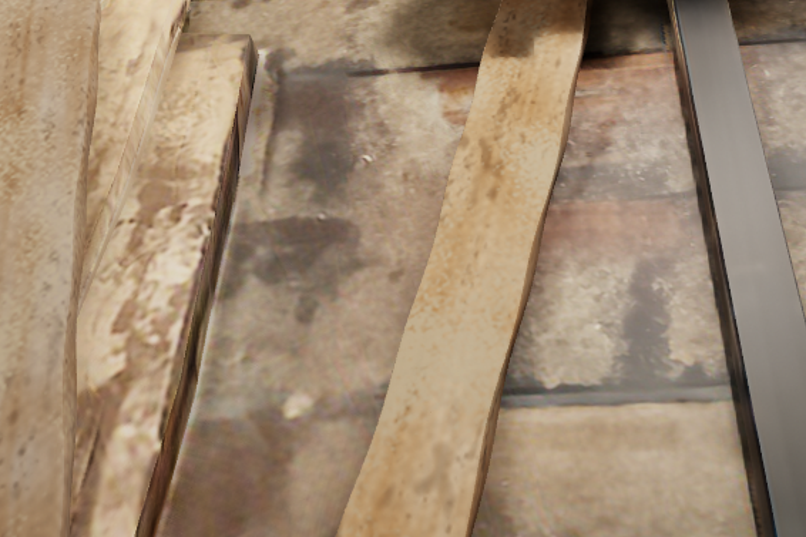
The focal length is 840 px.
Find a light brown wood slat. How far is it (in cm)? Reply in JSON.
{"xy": [409, 492], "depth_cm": 40.3}
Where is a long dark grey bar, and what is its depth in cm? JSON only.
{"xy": [731, 157], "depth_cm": 49.8}
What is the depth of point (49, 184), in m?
0.50
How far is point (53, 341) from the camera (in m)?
0.44
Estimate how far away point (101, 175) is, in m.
0.53
